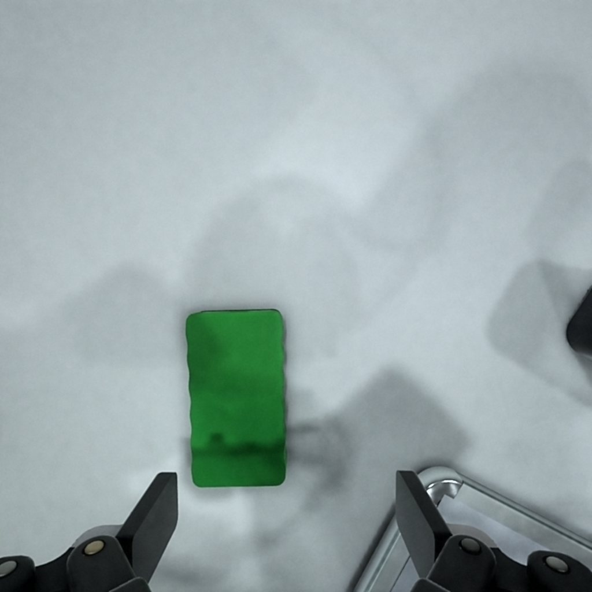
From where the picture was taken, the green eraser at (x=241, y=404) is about 198 millimetres away.
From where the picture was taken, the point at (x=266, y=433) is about 199 millimetres away.
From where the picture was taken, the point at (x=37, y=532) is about 222 millimetres away.
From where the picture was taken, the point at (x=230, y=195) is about 216 millimetres away.
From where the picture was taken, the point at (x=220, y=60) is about 214 millimetres away.
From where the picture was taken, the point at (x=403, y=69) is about 214 millimetres away.
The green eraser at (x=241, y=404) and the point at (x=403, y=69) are 227 millimetres apart.
